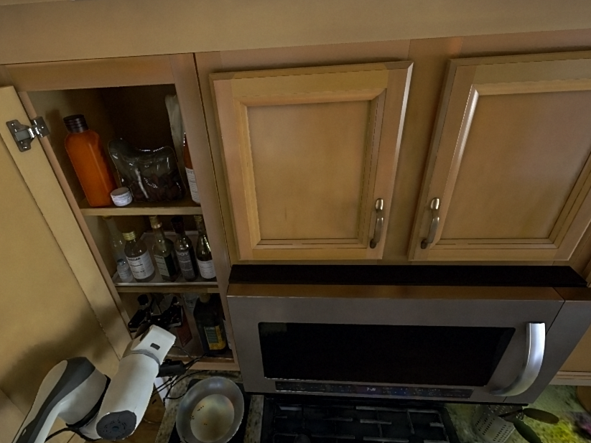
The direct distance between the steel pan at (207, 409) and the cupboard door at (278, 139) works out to forty-nine inches.
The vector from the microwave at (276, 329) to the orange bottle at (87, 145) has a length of twenty-three inches.
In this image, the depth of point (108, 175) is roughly twenty-seven inches.
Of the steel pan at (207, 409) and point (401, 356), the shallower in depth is point (401, 356).
